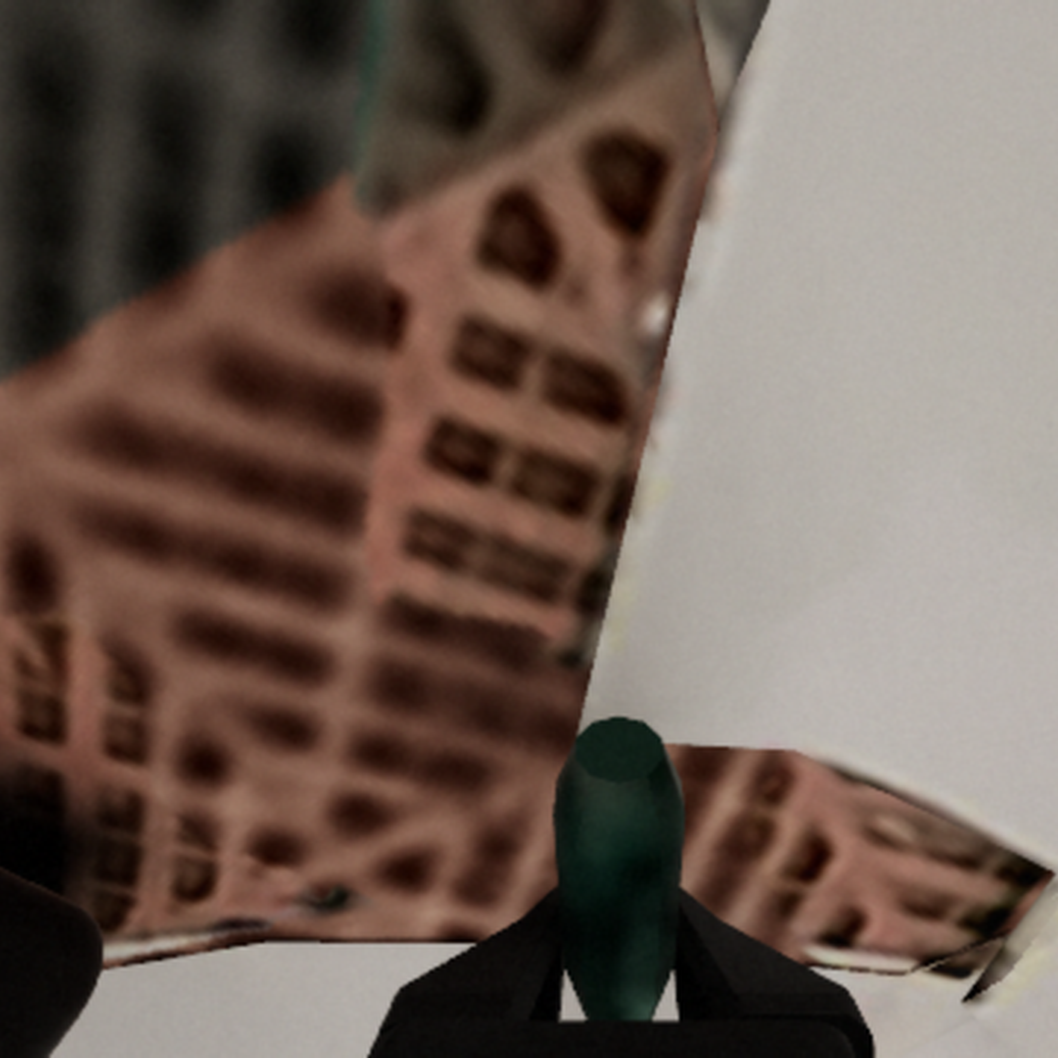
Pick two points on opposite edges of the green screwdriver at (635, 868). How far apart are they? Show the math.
Actual size ≈ 2.8 cm
Edge pixels: (556, 868), (681, 868)
Size in pixels = 681 − 556 = 125 px
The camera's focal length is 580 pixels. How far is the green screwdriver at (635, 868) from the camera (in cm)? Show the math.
Depth = focal length × actual size / size in pixels = 580 × 2.8 / 125 = 13.0 cm
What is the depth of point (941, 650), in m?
0.184
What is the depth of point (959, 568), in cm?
17.1
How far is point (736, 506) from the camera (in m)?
0.174
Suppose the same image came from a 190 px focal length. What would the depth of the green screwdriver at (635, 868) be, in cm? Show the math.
Depth = focal length × actual size / size in pixels = 190 × 2.8 / 125 = 4.3 cm
